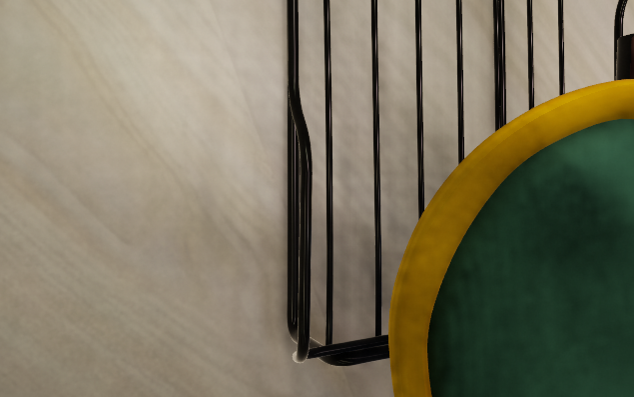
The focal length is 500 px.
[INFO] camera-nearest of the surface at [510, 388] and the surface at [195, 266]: the surface at [510, 388]
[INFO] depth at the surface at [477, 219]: 110 mm
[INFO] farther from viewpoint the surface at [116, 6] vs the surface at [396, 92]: the surface at [396, 92]
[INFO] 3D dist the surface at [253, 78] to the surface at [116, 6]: 52 mm
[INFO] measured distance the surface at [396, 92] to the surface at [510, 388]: 138 mm
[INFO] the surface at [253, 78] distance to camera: 189 mm
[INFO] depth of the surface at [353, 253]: 204 mm
